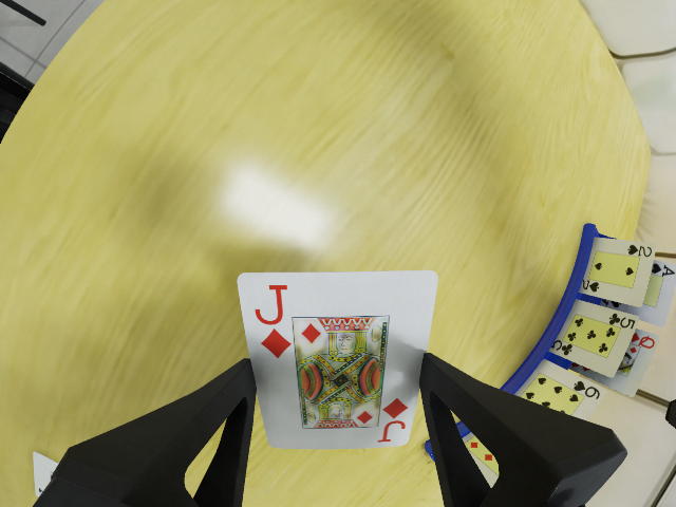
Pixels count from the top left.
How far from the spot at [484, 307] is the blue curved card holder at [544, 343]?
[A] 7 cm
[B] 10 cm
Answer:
[B] 10 cm
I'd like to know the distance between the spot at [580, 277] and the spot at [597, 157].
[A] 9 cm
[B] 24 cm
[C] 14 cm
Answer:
[C] 14 cm
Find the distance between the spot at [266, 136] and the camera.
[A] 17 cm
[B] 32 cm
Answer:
[A] 17 cm
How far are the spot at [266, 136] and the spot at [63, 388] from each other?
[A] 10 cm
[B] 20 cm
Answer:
[B] 20 cm
